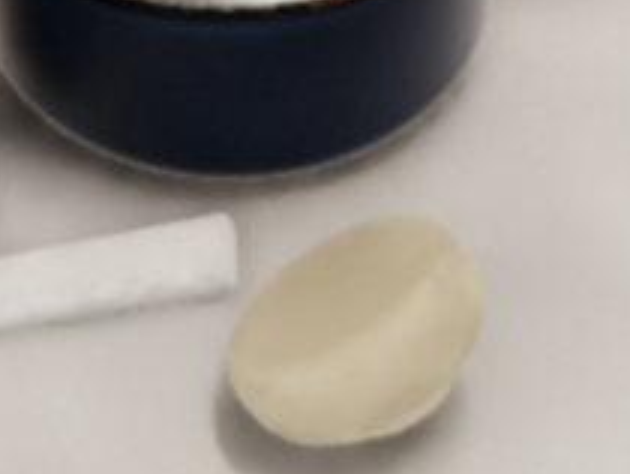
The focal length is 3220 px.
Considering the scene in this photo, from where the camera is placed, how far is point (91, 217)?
1013 millimetres

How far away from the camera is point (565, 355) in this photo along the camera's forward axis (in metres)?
0.978

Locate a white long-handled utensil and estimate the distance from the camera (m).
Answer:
(172, 262), 0.987 m

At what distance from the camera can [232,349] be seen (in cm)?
94.4

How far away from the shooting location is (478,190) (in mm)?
1020

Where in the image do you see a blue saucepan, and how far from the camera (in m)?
[295, 106], 0.985 m

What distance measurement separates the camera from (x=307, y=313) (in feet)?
3.065

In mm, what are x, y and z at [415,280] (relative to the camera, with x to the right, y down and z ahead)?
(29, 12, 916)

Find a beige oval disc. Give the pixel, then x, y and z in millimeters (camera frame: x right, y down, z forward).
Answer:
(322,343), at (2, 30, 915)

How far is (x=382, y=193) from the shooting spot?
1.019 metres

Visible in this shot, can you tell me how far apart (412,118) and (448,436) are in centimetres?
11.6

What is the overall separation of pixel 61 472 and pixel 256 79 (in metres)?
0.132

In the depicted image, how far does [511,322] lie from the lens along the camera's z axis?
986 millimetres

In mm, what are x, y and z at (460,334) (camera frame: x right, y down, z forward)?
(41, 28, 917)

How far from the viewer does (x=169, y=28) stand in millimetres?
956
